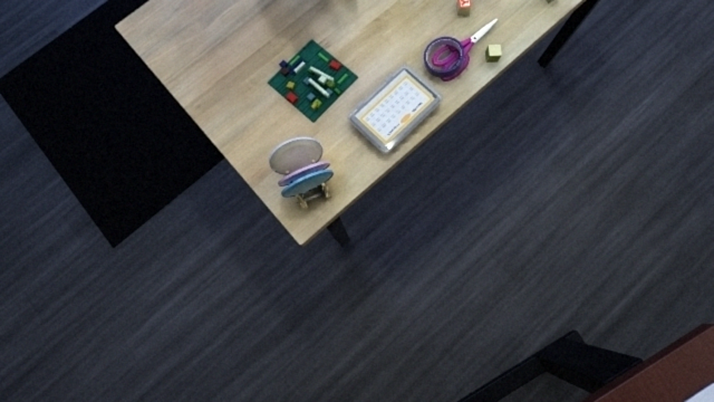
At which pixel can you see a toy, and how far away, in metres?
(308, 91), 0.949 metres

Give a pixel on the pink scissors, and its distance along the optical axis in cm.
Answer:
[446,63], 94.6 cm

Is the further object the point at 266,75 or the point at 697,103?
the point at 697,103

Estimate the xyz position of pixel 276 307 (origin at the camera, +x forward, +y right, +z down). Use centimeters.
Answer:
(172.2, -35.5, 46.8)

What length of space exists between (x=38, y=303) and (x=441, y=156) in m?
1.949

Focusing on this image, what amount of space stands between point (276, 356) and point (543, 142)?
1.551 meters

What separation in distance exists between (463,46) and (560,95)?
1.192 m

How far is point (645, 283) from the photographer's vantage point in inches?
66.34

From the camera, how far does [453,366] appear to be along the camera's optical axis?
1.642 m

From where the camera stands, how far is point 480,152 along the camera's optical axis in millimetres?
1839

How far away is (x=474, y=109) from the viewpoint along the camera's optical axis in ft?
6.188

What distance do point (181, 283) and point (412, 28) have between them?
1.452m

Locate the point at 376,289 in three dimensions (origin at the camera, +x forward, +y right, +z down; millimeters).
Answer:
(1722, 86, 390)

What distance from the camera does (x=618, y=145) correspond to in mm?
1821

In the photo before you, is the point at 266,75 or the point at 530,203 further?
the point at 530,203

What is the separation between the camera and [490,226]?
5.784ft

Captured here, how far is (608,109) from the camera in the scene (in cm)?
186.0

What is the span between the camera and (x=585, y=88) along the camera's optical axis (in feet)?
6.194

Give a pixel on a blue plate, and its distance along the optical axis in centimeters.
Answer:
[301,185], 80.1 centimeters

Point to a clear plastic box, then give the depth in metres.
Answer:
(388, 126), 0.882 metres

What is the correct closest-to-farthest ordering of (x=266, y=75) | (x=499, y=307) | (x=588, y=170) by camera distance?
(x=266, y=75), (x=499, y=307), (x=588, y=170)
